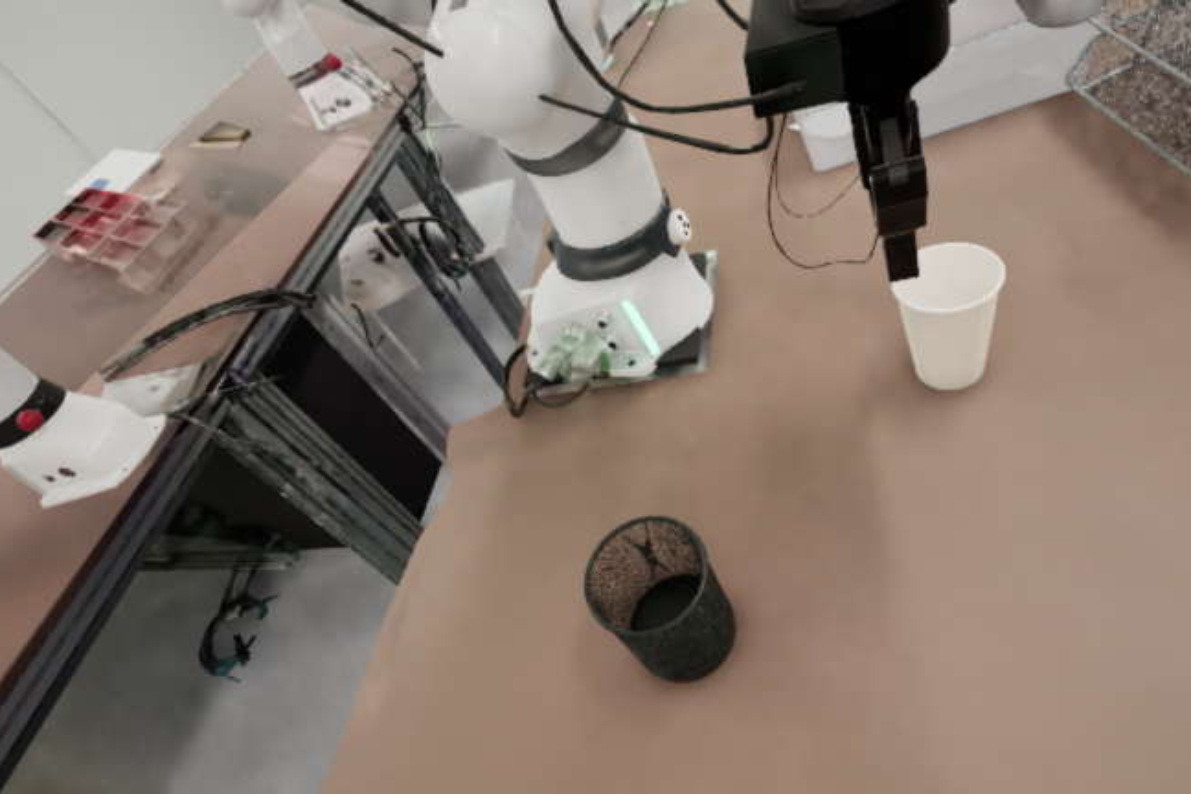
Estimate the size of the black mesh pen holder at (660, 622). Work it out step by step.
Physical span ≈ 12.4 cm
Edge pixels: (605, 536), (726, 657)
Apparent span = √((726 - 605)² + (657 - 536)²) = 171 px
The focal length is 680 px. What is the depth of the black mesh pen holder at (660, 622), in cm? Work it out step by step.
Distance from the camera = focal length × physical span / apparent span = 680 × 12.4 / 171 = 49.3 cm
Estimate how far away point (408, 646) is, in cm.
61.8
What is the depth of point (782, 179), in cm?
87.4
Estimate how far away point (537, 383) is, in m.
0.762
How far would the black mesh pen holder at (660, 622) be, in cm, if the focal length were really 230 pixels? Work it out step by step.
Distance from the camera = focal length × physical span / apparent span = 230 × 12.4 / 171 = 16.7 cm
